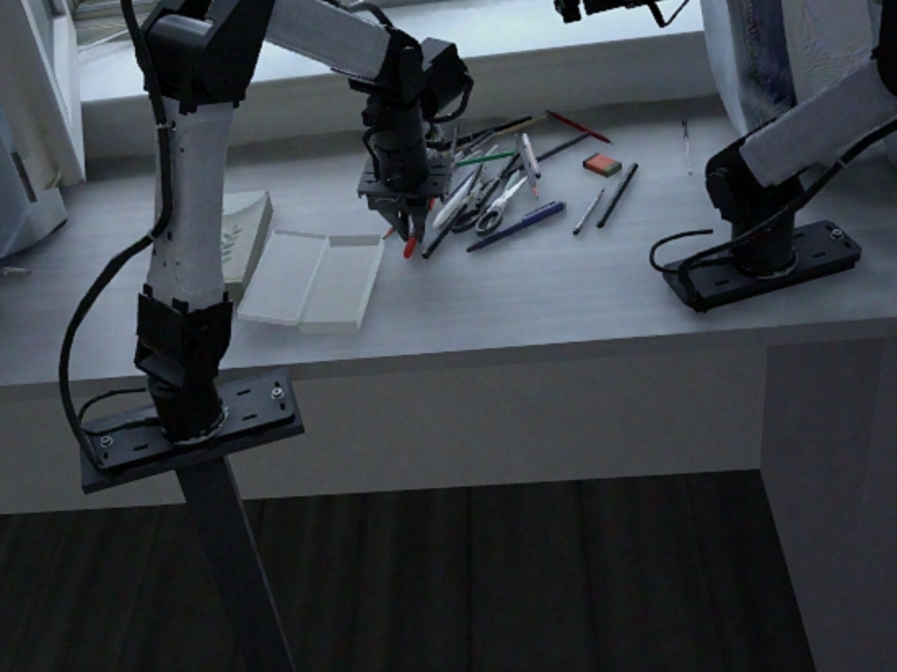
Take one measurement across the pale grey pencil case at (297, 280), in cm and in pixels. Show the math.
Physical span ≈ 14.3 cm
Opposite edges: (252, 278), (372, 285)
Span in the image = √((372 - 252)² + (285 - 278)²) = 120 px
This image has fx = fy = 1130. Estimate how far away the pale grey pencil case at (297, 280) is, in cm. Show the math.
Distance from the camera = focal length · physical span / span in the image = 1130 · 14.3 / 120 = 134.7 cm
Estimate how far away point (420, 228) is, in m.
1.316
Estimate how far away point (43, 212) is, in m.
1.491
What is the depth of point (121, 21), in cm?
171.9
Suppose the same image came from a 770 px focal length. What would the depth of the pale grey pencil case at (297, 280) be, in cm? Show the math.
Distance from the camera = focal length · physical span / span in the image = 770 · 14.3 / 120 = 91.8 cm
